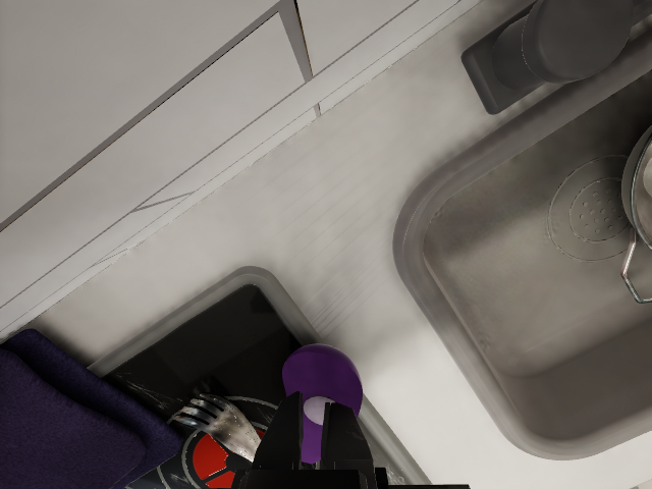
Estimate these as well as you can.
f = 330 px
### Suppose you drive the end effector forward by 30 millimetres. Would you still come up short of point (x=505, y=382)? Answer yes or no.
Yes.

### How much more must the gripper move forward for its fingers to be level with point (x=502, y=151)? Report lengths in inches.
Roughly 0.6 inches.

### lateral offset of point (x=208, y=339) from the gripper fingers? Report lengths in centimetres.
Something like 5.4 centimetres left.

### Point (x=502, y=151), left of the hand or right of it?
From what I can see, right.

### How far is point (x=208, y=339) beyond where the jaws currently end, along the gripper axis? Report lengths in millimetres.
Approximately 26 millimetres.

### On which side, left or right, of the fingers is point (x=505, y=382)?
The answer is right.

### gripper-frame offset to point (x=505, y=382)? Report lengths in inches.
Shift 4.7 inches right, 1.1 inches down and 2.5 inches forward.

